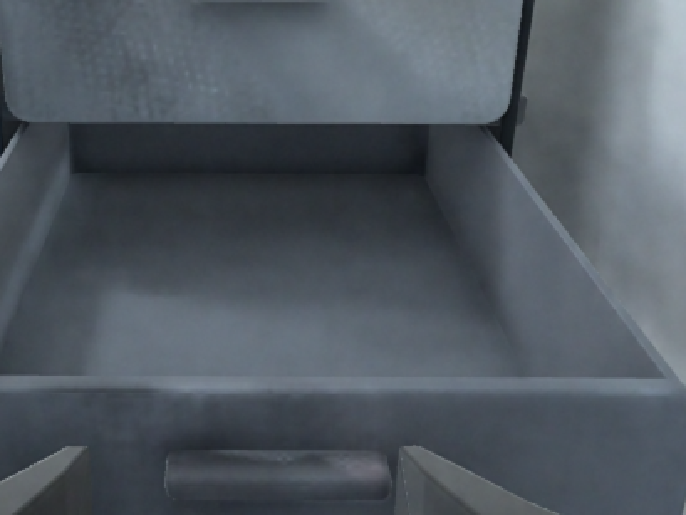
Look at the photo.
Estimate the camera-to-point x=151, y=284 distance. About 23.0 centimetres
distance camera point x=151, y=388 About 12.6 centimetres
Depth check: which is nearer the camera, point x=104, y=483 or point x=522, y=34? Point x=104, y=483
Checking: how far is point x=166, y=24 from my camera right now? About 20.6 centimetres
